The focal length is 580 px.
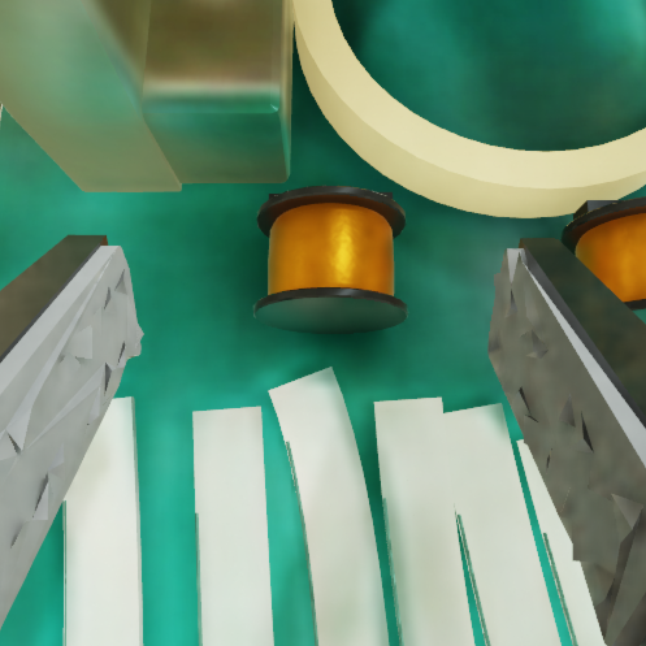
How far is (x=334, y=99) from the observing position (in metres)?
0.121

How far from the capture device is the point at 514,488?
0.365 feet

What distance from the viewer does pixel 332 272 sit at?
0.097m

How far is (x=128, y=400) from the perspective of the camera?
0.114 m

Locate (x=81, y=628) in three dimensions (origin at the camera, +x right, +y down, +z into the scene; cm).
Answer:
(-4.3, 5.5, 10.6)

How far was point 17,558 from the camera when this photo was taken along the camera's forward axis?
4.5 centimetres

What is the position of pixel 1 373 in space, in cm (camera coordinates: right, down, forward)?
(-2.5, 0.4, 4.6)

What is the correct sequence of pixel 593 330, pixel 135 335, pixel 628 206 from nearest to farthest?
pixel 593 330 → pixel 135 335 → pixel 628 206

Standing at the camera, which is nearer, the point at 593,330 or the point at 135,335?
the point at 593,330

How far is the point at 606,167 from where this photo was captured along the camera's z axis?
0.113 m

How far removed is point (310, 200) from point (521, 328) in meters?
0.052

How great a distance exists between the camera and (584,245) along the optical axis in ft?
0.353

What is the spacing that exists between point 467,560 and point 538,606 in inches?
0.59

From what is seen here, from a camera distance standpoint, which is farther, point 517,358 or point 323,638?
point 323,638

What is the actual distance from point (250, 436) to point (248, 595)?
29 millimetres

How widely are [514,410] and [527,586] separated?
0.210ft

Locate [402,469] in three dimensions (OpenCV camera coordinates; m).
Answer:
(0.015, 0.028, 0.112)

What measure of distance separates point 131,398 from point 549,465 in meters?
0.085

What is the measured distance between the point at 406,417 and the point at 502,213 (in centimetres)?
4.9

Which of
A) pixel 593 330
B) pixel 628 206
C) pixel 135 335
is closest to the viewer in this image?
pixel 593 330

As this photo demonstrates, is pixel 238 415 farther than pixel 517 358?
Yes

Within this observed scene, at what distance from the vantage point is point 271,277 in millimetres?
104

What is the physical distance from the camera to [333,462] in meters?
0.113
